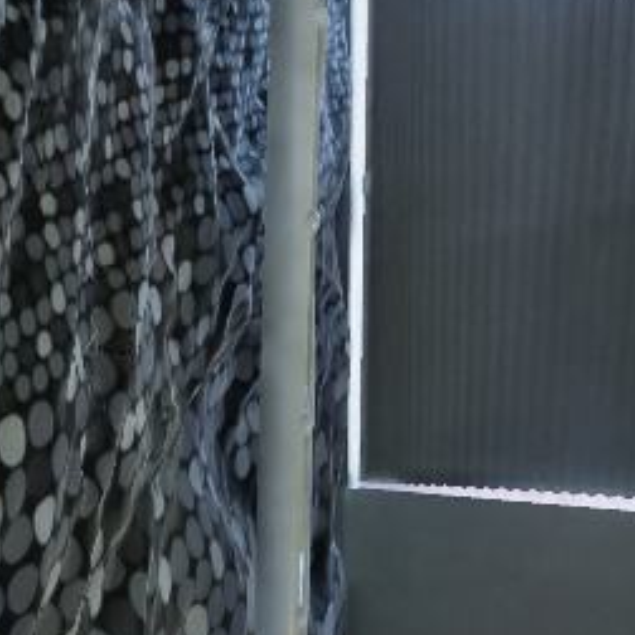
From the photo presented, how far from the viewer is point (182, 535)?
0.91 m

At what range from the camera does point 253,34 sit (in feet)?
3.53

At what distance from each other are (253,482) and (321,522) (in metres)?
0.37

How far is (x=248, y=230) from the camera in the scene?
3.190 feet

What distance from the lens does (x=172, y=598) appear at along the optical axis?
889mm

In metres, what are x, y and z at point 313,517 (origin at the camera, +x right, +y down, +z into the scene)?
(-0.005, 0.223, 1.459)

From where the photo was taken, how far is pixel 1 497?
587mm

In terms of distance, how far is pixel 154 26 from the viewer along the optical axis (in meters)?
0.83

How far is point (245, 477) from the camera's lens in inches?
45.93

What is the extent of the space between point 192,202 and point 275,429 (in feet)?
2.32

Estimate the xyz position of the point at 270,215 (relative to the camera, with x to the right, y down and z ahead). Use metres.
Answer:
(-0.006, -0.013, 0.173)

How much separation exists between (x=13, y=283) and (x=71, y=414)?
0.08 meters

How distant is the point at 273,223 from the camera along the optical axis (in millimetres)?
172

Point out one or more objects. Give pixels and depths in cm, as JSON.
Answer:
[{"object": "wire shelf", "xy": [291, 452], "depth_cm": 17.5}]
